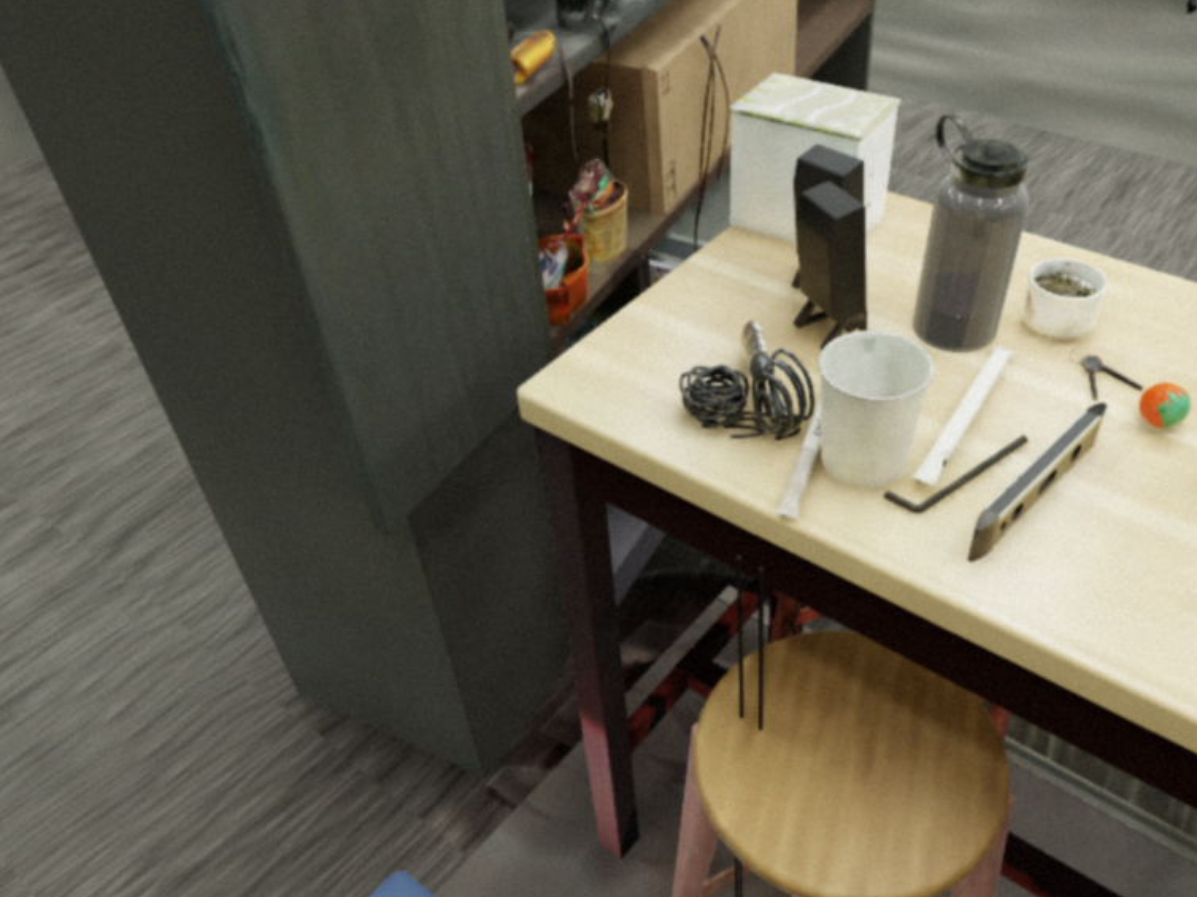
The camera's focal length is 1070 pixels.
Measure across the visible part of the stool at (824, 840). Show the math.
True size ≈ 37.9 cm
Opposite edges: (681, 824), (1001, 862)
Apparent size = sqrt((1001 - 681)^2 + (862 - 824)^2) = 322 px
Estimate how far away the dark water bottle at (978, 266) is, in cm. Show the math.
True size ≈ 8.9 cm
Opposite edges: (924, 256), (1010, 272)
Apparent size = sqrt((1010 - 924)^2 + (272 - 256)^2) = 87 px
Distance = focal length * true size / apparent size = 1070 * 8.9 / 87 = 109.5 cm
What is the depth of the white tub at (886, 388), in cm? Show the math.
True size ≈ 14.6 cm
Opposite edges: (874, 330), (880, 487)
Apparent size = sqrt((880 - 874)^2 + (487 - 330)^2) = 157 px
Distance = focal length * true size / apparent size = 1070 * 14.6 / 157 = 99.5 cm
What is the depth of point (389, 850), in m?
1.831
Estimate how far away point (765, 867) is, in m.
1.069
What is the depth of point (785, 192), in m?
1.293
